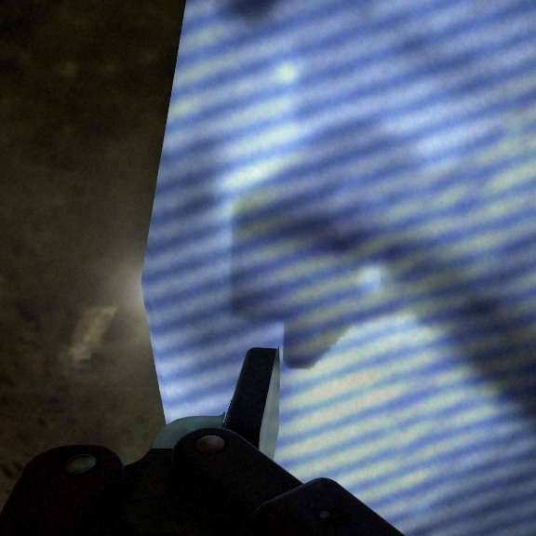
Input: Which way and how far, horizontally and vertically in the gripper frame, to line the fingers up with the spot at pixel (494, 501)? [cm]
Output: right by 1.3 centimeters, down by 4.3 centimeters
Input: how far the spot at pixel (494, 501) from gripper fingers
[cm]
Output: 4.5 centimeters
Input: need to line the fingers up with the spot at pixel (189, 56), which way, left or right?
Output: left
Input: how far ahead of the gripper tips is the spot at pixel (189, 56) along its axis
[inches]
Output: 0.5 inches
